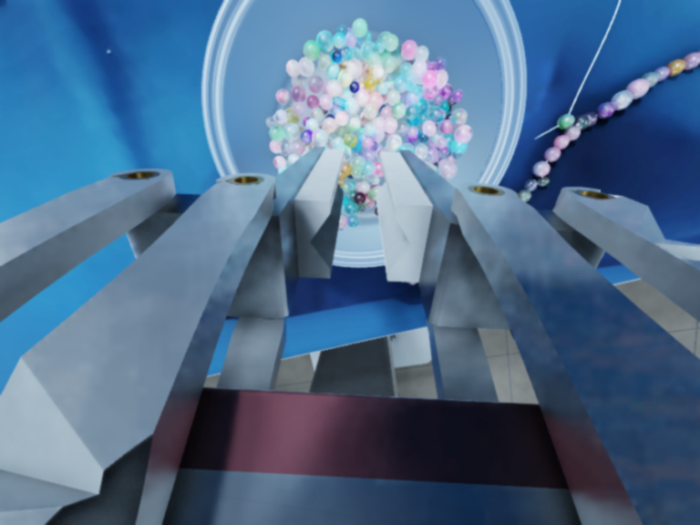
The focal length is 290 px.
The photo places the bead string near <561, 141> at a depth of 17.5cm.
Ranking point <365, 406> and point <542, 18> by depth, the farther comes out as point <542, 18>.
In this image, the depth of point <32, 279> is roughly 2.7cm.
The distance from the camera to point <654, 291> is 93.7cm.
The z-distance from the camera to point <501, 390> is 106.4cm.
